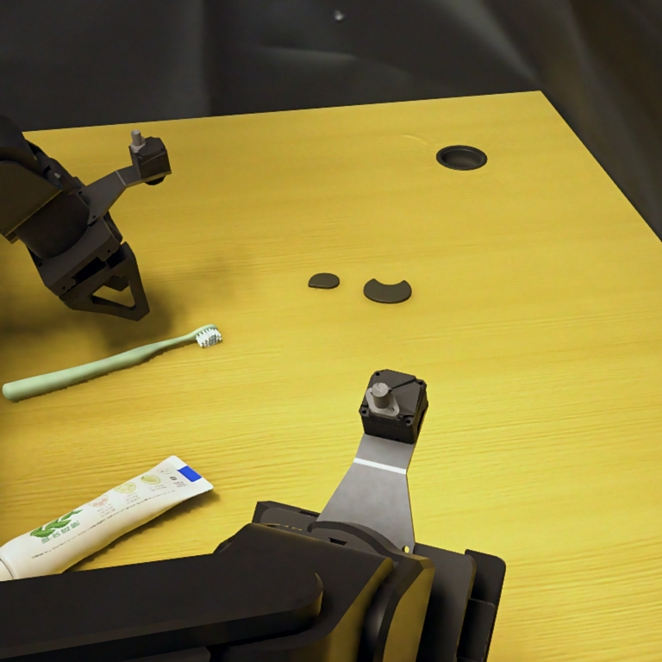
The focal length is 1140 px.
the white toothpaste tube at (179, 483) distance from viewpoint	0.826 m
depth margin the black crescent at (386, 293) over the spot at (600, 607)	0.286 m
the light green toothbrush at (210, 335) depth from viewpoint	0.982 m
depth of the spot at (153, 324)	1.015 m
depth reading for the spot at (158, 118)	1.682 m
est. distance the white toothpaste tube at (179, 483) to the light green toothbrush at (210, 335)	0.189 m
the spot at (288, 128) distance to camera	1.325 m
